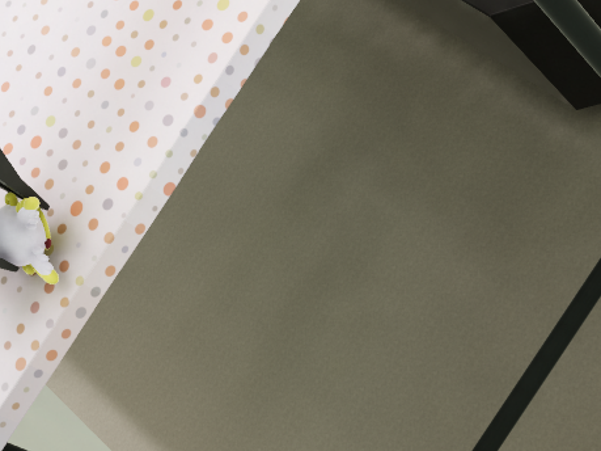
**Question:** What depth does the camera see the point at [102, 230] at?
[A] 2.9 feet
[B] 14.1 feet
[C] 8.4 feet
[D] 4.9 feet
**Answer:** A

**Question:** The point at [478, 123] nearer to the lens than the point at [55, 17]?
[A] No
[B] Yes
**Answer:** A

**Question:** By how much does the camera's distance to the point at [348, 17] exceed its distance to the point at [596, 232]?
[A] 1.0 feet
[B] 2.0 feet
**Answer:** A

